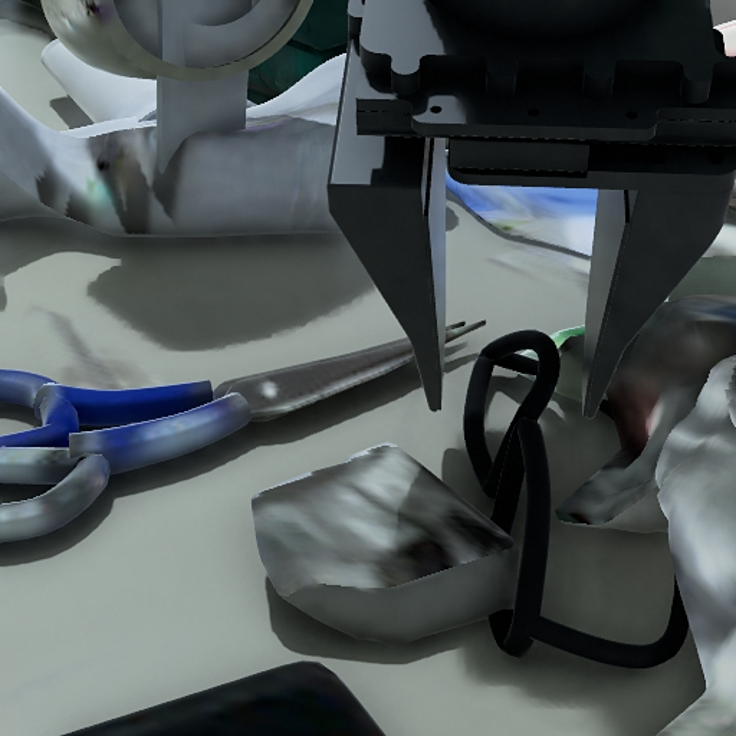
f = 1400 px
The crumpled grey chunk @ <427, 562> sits 11.8 inches from the camera.
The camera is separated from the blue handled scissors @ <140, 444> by 13.9 inches.
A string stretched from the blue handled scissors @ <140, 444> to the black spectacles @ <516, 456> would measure 3.7 inches.
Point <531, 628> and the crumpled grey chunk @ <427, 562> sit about 1.1 inches from each other.
